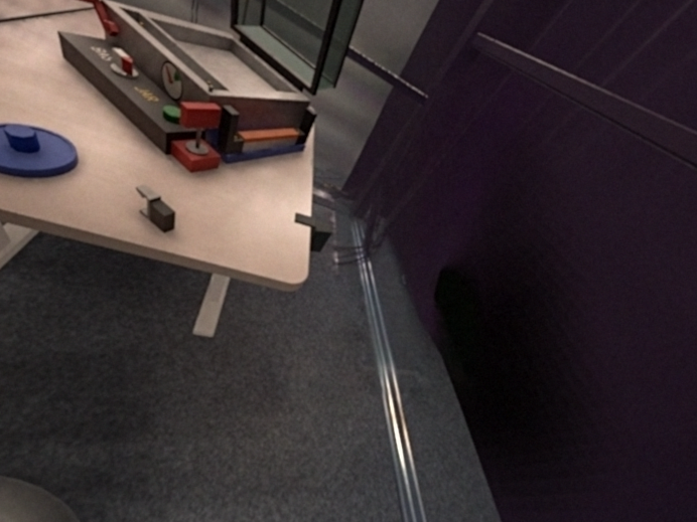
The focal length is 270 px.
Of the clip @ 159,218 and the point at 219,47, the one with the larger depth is the point at 219,47.
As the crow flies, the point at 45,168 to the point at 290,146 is 32.1 cm.
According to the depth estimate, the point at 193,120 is 29.8 cm from the camera.
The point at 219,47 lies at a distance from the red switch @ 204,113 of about 29.5 cm.
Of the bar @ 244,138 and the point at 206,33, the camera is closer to the bar @ 244,138.
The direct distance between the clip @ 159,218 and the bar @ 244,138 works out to 18.6 cm.
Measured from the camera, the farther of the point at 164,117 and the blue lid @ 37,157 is the point at 164,117.
